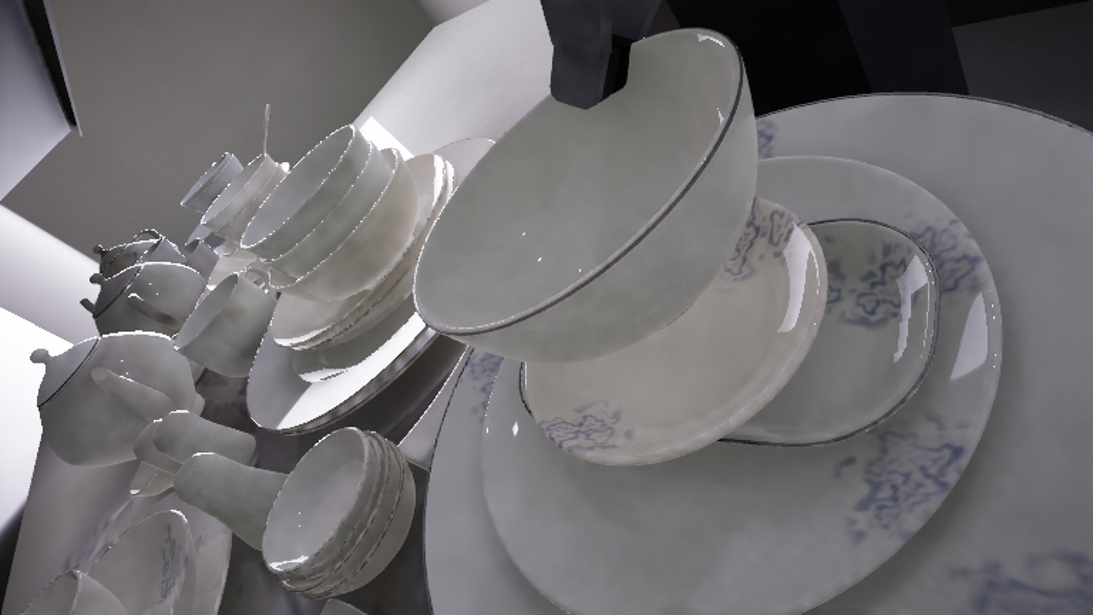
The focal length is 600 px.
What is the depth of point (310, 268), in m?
0.397
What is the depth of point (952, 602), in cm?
14.0
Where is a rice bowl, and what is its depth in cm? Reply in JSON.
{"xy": [293, 209], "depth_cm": 46.2}
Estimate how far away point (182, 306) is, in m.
0.786
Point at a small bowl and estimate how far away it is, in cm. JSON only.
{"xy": [298, 530], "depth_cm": 30.5}
